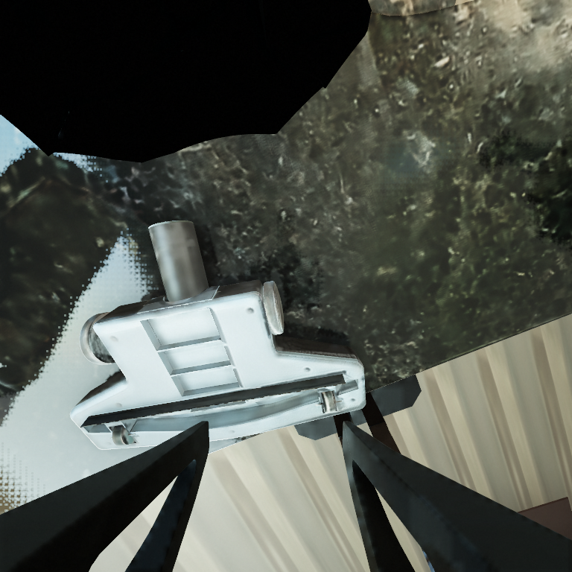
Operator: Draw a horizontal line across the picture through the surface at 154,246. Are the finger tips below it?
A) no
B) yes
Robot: B)
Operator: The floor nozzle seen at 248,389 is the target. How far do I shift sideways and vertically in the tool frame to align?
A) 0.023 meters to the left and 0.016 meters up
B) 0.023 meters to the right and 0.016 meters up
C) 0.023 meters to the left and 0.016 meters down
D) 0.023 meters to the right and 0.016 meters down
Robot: C)
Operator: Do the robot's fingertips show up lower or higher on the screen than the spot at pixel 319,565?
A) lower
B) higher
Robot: B)
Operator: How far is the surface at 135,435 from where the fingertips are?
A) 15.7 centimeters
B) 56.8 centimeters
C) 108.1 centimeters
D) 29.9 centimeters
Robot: A)
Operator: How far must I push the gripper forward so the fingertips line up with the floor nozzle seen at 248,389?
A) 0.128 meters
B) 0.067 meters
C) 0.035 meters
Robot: B)
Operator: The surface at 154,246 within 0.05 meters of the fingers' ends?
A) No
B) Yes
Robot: A)
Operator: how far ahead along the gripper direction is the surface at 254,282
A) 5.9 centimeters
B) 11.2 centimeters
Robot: A)
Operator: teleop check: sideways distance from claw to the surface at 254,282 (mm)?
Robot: 17 millimeters to the left
